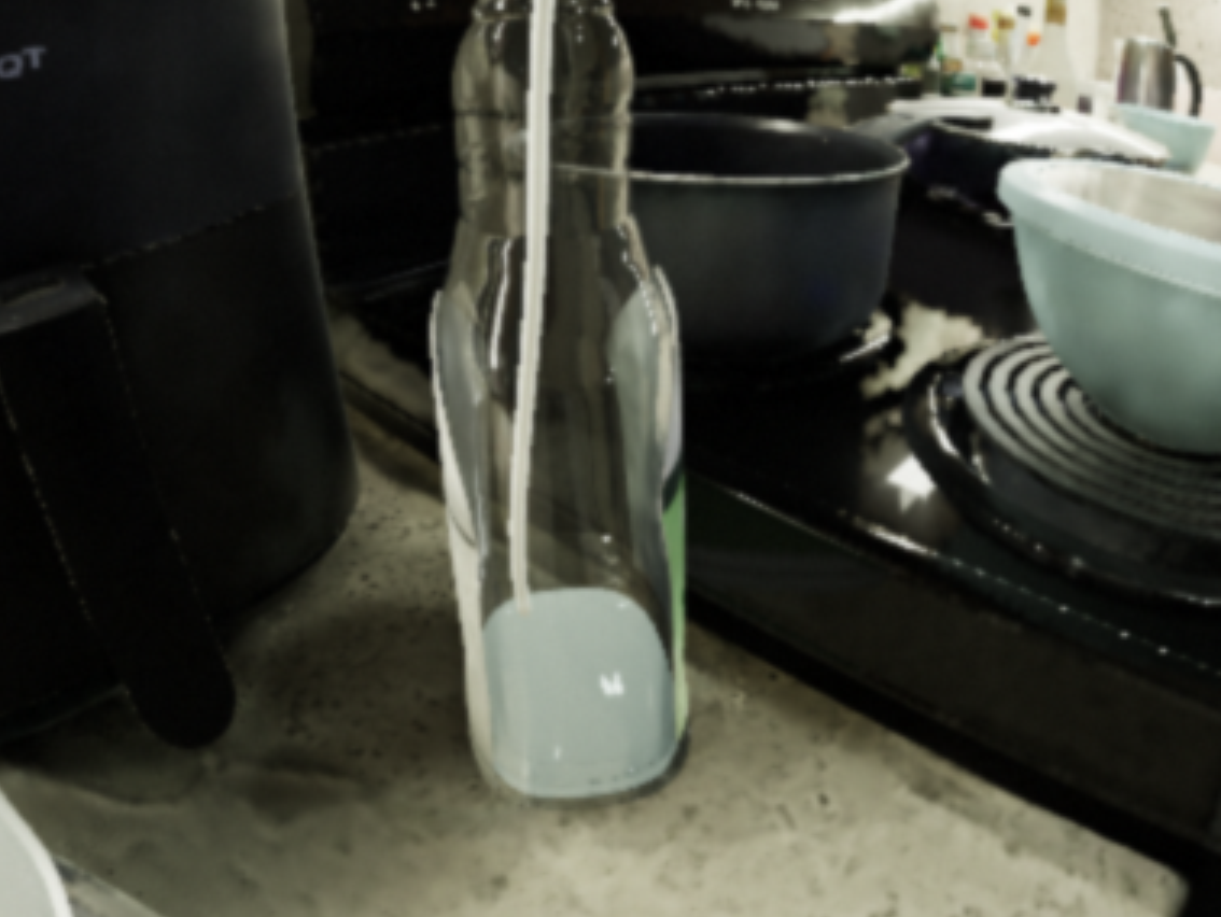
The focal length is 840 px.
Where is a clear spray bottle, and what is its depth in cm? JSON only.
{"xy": [586, 318], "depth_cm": 17.6}
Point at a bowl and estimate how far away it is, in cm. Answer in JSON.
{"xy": [1141, 369], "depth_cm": 25.6}
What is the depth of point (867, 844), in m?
0.211
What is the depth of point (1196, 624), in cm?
21.9
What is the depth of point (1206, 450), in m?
0.284
